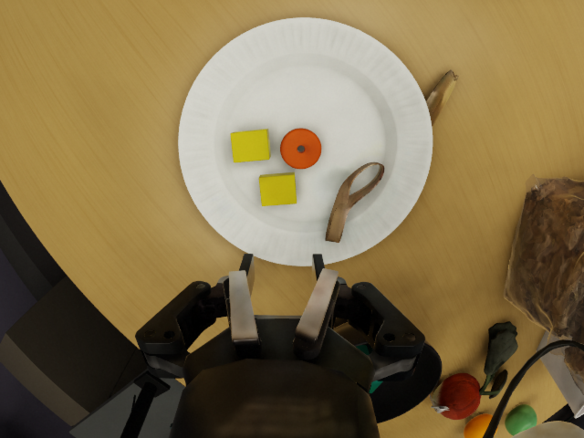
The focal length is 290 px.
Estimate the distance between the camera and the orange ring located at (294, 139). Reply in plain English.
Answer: It's 245 millimetres away.
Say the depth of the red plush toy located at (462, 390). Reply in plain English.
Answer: 329 millimetres.
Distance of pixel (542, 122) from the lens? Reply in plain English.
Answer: 242 millimetres or so.
